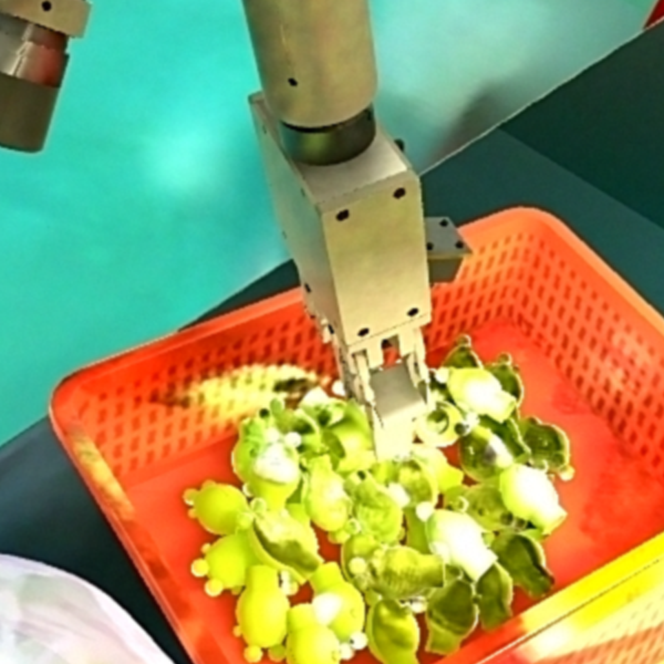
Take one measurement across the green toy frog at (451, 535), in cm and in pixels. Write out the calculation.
Physical size ~ 5.8 cm
Endpoints: (419, 503), (486, 570)
Size in pixels = sqrt((486 - 419)**2 + (570 - 503)**2) = 95 px
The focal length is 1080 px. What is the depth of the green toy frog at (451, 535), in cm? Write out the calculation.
Depth = focal length * physical size / size in pixels = 1080 * 5.8 / 95 = 65.9 cm
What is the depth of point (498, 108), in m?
2.310
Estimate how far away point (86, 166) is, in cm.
205.2
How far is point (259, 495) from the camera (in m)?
0.687
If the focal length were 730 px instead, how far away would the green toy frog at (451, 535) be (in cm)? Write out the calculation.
Depth = focal length * physical size / size in pixels = 730 * 5.8 / 95 = 44.6 cm
